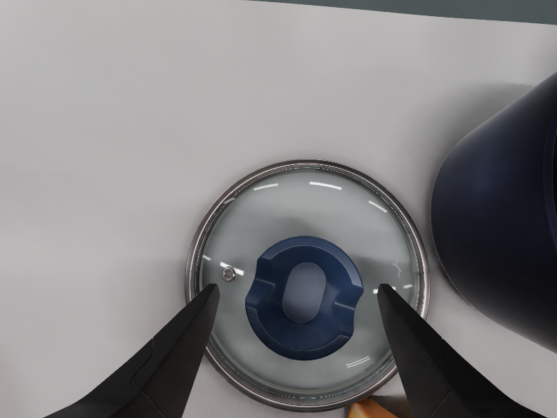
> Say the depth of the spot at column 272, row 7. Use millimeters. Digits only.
192
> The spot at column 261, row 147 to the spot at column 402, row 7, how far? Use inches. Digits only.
54
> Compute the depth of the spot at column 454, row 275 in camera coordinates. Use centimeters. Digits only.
13
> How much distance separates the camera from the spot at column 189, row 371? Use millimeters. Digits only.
97
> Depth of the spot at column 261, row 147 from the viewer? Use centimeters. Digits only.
18
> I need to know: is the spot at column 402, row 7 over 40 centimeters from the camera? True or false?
True
